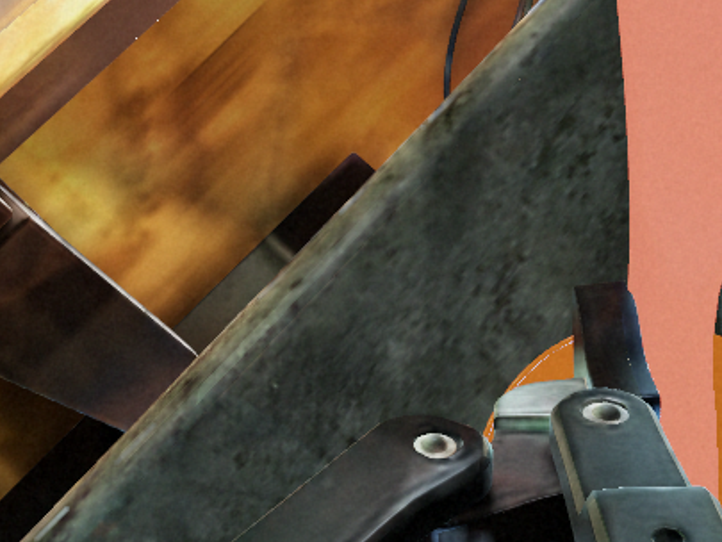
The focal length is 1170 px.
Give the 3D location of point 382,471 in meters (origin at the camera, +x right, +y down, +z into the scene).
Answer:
(0.002, 0.020, 0.115)

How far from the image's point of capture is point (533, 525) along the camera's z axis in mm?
119

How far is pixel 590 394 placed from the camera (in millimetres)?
126

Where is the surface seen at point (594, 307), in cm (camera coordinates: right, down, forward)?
(3.1, 0.5, 15.4)

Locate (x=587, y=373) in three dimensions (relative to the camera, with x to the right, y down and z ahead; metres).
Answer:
(0.028, 0.012, 0.140)

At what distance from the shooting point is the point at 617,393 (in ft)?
0.413

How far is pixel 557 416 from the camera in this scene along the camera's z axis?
0.122 metres

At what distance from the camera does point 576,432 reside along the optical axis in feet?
0.388

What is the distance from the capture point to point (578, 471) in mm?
111

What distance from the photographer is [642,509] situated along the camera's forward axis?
97 mm

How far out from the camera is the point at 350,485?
114 millimetres

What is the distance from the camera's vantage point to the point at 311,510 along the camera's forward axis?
0.361 feet
